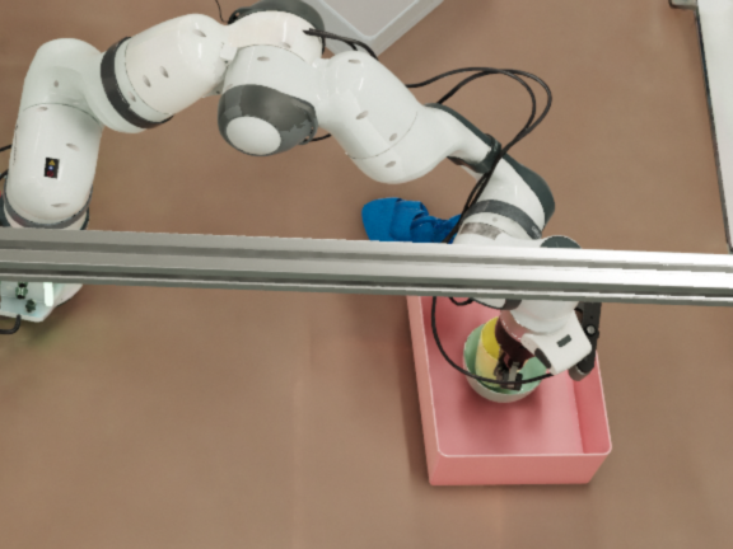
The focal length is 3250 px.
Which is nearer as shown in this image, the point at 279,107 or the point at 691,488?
the point at 279,107

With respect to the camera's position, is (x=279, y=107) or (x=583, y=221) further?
(x=583, y=221)

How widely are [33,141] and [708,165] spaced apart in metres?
1.134

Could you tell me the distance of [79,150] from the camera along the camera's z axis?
4109mm

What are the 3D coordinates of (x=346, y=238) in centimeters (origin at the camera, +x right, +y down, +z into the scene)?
(-2.8, -5.1, 459.4)

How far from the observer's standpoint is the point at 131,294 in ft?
14.724

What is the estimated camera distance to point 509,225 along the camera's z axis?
4161 mm

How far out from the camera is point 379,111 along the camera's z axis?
3971mm

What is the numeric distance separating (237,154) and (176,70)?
668 mm

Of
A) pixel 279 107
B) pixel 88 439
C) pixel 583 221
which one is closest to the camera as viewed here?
pixel 279 107

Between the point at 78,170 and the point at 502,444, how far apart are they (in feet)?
2.466

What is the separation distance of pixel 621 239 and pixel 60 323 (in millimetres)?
826

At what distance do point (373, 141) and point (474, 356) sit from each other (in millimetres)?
615

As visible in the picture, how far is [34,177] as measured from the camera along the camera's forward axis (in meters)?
4.082

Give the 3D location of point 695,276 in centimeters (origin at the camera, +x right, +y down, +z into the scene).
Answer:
(32.9, 0.2, 325.5)

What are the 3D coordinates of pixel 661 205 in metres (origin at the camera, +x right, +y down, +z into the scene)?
(0.427, -0.101, 4.714)

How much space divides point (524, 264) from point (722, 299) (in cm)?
20.6

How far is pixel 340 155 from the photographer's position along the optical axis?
4664 millimetres

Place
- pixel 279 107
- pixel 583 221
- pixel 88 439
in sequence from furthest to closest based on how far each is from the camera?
pixel 583 221 → pixel 88 439 → pixel 279 107

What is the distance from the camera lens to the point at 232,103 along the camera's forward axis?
3.932 meters

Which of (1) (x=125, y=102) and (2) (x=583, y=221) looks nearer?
(1) (x=125, y=102)

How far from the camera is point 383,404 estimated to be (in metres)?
4.466

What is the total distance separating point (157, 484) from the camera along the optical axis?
14.252 feet
